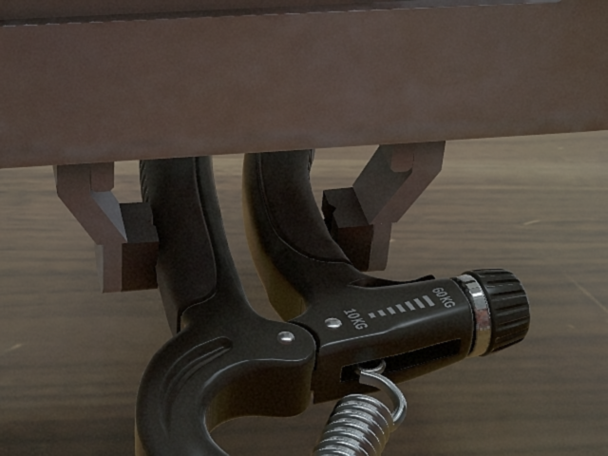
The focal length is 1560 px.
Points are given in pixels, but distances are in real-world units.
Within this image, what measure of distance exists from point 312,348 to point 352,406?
0.063ft

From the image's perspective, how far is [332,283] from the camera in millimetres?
385

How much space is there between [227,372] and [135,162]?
19.5cm

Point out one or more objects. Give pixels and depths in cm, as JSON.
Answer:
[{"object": "black grip strengthener", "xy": [238, 366], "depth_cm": 36.1}]

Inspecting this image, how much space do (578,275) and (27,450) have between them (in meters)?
0.190

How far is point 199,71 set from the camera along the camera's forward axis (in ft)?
1.171

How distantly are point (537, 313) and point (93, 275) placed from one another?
0.140 metres

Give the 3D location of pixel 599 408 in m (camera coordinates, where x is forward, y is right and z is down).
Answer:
(0.455, 0.086, 0.053)

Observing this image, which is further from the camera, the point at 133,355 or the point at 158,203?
the point at 133,355

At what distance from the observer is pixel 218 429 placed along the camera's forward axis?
1.432 feet

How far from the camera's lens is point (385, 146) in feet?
1.306

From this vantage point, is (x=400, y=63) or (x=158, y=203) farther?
(x=158, y=203)

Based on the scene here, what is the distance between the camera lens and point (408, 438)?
0.439 meters

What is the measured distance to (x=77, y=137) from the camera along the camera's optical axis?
35.9 centimetres

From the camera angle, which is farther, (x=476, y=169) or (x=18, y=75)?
(x=476, y=169)

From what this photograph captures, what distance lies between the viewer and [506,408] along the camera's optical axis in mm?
453

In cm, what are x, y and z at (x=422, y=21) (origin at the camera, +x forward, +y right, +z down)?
(36.2, 2.7, -4.8)

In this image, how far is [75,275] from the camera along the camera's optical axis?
488mm
